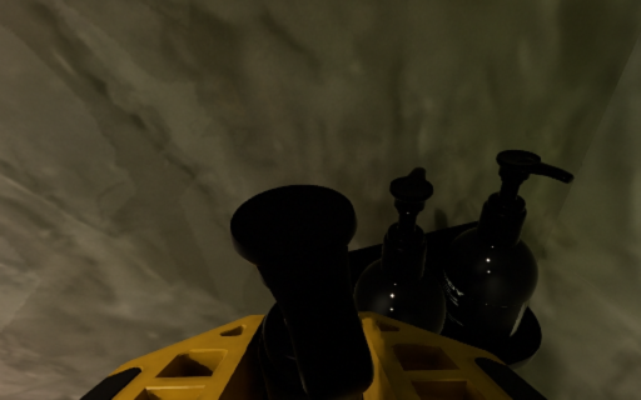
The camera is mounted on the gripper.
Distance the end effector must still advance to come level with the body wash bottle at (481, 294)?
About 102 millimeters.

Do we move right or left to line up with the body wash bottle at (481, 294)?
Right.

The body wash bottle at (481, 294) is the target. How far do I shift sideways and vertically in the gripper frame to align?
127 millimeters right / 76 millimeters down.

